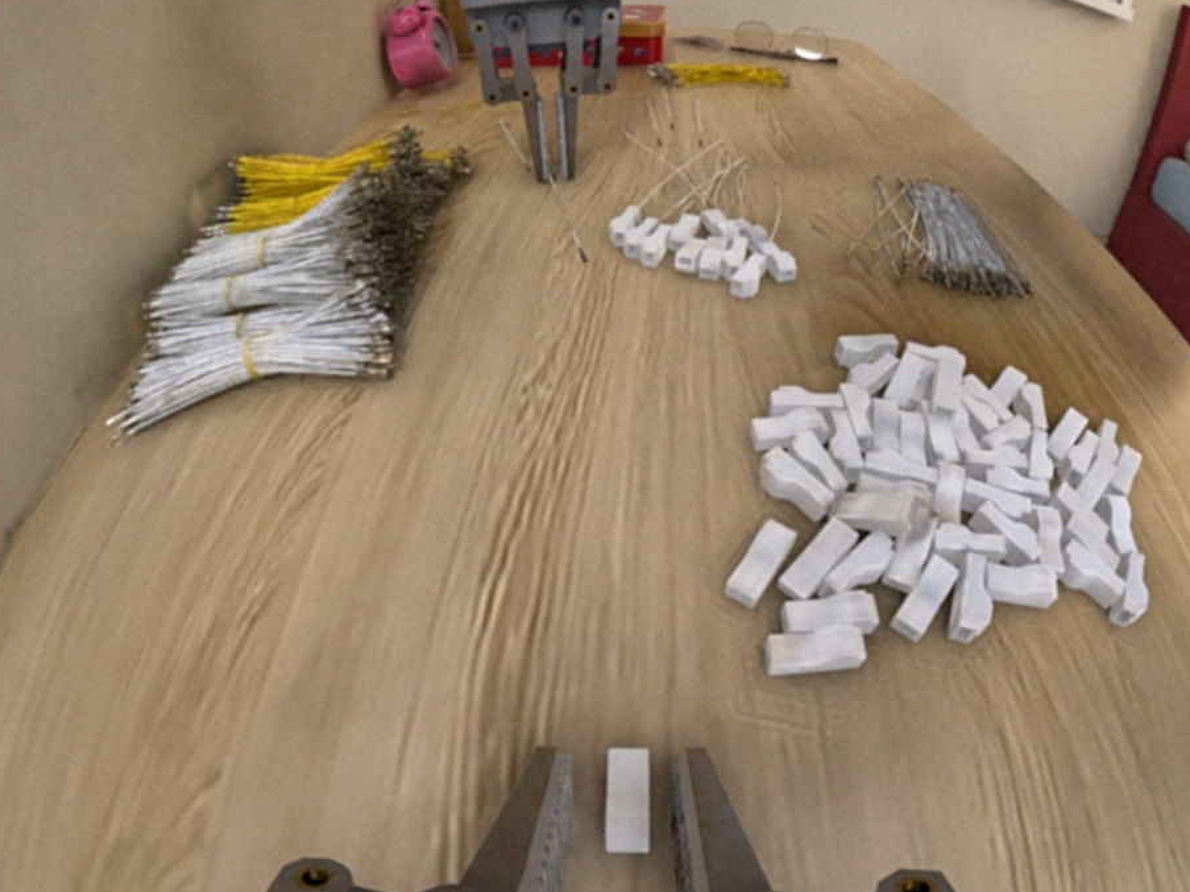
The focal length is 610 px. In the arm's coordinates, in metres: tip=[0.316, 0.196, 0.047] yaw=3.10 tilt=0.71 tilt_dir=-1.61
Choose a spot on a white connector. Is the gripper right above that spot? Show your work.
White connector: pixel (622, 801)
Spot straight below the gripper: (622, 803)
Offset right in the image ~ 0.000 m
Offset up in the image ~ 0.000 m
Image right, in the arm's axes = (cos(yaw), sin(yaw)) = (cos(3.10), sin(3.10)) = (-0.999, 0.042)
Image up, in the arm's axes = (-sin(yaw), cos(yaw)) = (-0.042, -0.999)
Move = offset right * image right + offset up * image up = 0.000 * (-0.999, 0.042) + 0.000 * (-0.042, -0.999) = (0.000, 0.000) m
Goal = tip + move = (0.316, 0.196) + (0.000, 0.000) = (0.316, 0.196) m
Distance to move = sqrt(0.000**2 + 0.000**2) = 0.000 m
Lined up (within 0.02 m)? 0.000 < 0.02, so yes
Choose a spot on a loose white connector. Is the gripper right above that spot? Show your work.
Loose white connector: pixel (882, 514)
Spot straight below the gripper: (622, 803)
Offset right in the image ~ 0.078 m
Offset up in the image ~ 0.077 m
Image right, in the arm's axes = (cos(yaw), sin(yaw)) = (cos(3.10), sin(3.10)) = (-0.999, 0.042)
Image up, in the arm's axes = (-sin(yaw), cos(yaw)) = (-0.042, -0.999)
Move = offset right * image right + offset up * image up = 0.078 * (-0.999, 0.042) + 0.077 * (-0.042, -0.999) = (-0.081, -0.074) m
Goal = tip + move = (0.316, 0.196) + (-0.081, -0.074) = (0.235, 0.122) m
Distance to move = sqrt((-0.081)**2 + (-0.074)**2) = 0.110 m
Lined up (within 0.02 m)? 0.110 >= 0.02, so no
